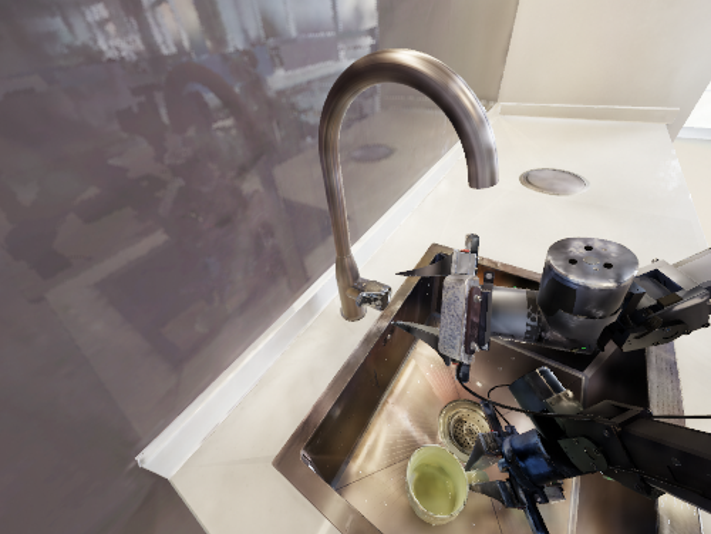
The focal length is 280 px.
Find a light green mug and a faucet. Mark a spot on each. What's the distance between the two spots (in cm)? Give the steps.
Light green mug: at (431, 463), depth ≈ 49.0 cm
Faucet: at (474, 121), depth ≈ 20.3 cm
Offset across the image ≈ 46.5 cm
Depth offset = 49.0 − 20.3 = 28.7 cm
Distance = √(offset across the image² + depth offset²) = √(46.5² + 28.7²) = 54.6 cm
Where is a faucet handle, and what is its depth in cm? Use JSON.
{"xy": [373, 298], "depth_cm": 38.5}
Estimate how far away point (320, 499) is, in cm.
31.4
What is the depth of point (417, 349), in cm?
67.1
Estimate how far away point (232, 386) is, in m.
0.391
